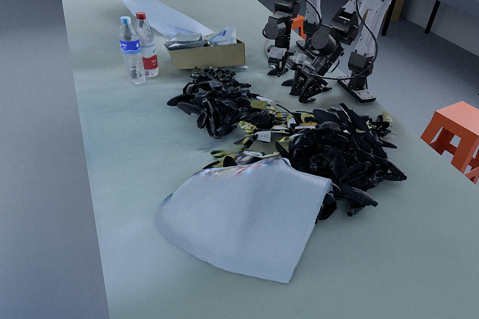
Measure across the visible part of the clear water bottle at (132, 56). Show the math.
Actual size ≈ 20.2 cm
Endpoints: (126, 24), (138, 84)
Size in the image = √((138 − 126)² + (84 − 24)²) = 61 px
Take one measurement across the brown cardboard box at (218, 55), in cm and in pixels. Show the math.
Actual size ≈ 28.9 cm
Endpoints: (171, 59), (245, 53)
Size in the image = √((245 − 171)² + (59 − 53)²) = 74 px
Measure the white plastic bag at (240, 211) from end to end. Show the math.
Actual size ≈ 25.3 cm
Endpoints: (214, 265), (267, 159)
Size in the image = √((267 − 214)² + (265 − 159)²) = 119 px
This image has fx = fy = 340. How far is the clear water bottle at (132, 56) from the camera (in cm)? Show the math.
Distance from the camera = focal length × actual size / size in the image = 340 × 20.2 / 61 = 112.6 cm
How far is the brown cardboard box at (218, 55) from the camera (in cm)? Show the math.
Distance from the camera = focal length × actual size / size in the image = 340 × 28.9 / 74 = 132.8 cm
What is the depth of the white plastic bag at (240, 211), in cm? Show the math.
Distance from the camera = focal length × actual size / size in the image = 340 × 25.3 / 119 = 72.3 cm
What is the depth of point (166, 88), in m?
1.257
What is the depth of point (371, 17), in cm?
118.8
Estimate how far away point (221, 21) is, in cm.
185.3
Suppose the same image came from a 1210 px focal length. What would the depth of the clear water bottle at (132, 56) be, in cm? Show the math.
Distance from the camera = focal length × actual size / size in the image = 1210 × 20.2 / 61 = 400.7 cm
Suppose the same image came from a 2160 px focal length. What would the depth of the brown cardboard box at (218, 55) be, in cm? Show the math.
Distance from the camera = focal length × actual size / size in the image = 2160 × 28.9 / 74 = 843.6 cm
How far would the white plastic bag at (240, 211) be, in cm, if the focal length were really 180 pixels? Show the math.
Distance from the camera = focal length × actual size / size in the image = 180 × 25.3 / 119 = 38.3 cm
